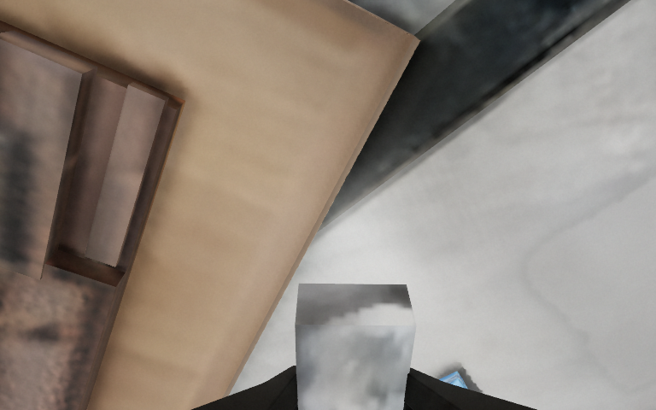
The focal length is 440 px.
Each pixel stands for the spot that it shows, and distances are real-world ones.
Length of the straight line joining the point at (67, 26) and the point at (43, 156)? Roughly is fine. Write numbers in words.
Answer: six centimetres
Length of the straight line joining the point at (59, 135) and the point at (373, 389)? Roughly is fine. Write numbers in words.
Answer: seventeen centimetres
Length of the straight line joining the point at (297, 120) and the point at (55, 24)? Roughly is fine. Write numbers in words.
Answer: twelve centimetres
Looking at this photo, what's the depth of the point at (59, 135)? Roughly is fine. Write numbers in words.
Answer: nineteen centimetres
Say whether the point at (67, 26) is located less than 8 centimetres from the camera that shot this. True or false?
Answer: false
